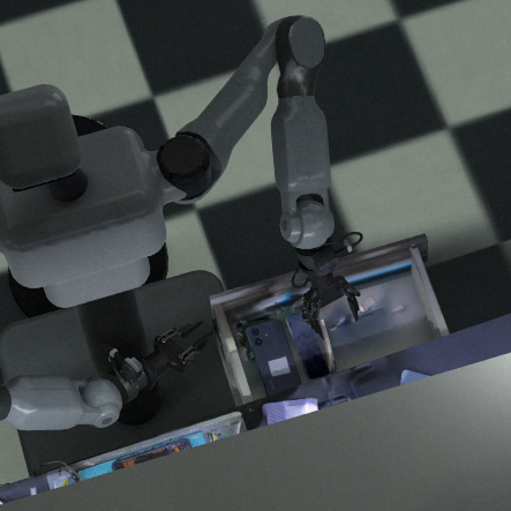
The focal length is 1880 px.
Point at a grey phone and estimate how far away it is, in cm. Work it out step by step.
Position in the image: (270, 363)
Edges: (256, 362), (291, 350)
Size in the image = √((291 − 256)² + (362 − 350)²) = 37 px
Physical size ≈ 7.8 cm
Distance from the camera = focal length × physical size / size in the image = 1880 × 7.8 / 37 = 396.3 cm
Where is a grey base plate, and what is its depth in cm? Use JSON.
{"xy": [237, 425], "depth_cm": 378.8}
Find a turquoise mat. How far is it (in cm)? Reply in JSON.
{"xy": [106, 466], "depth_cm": 375.0}
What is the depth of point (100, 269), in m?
3.588
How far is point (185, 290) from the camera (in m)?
4.582
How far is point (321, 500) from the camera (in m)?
3.262
